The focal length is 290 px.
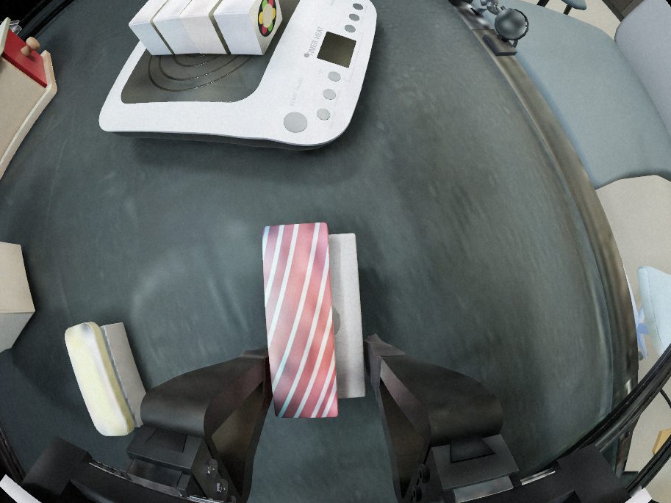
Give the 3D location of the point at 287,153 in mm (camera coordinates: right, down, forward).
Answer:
(-30, -63, 175)

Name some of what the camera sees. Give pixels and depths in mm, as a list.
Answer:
- white sushi roll (254, 21): 118 mm
- white stove (341, 29): 154 mm
- white sushi slice (178, 42): 134 mm

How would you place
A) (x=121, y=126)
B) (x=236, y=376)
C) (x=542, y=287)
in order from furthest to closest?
(x=542, y=287)
(x=121, y=126)
(x=236, y=376)

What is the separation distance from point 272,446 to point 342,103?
8.48 inches

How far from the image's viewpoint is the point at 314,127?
0.15 meters

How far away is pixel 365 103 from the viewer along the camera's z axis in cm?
17.8

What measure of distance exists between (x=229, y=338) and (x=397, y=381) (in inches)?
4.63

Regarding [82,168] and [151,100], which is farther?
[82,168]

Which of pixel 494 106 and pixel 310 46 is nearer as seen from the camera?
pixel 310 46

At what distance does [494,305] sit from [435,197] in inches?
3.10

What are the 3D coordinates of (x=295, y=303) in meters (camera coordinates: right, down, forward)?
(-0.015, 0.020, 0.108)

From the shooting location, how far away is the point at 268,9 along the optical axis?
12.5 cm

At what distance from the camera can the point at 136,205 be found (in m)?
0.17

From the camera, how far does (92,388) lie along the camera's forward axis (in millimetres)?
127

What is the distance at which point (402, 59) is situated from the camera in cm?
18.3

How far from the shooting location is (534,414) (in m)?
0.15

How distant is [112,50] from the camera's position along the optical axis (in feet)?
0.64

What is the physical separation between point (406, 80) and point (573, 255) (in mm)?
179
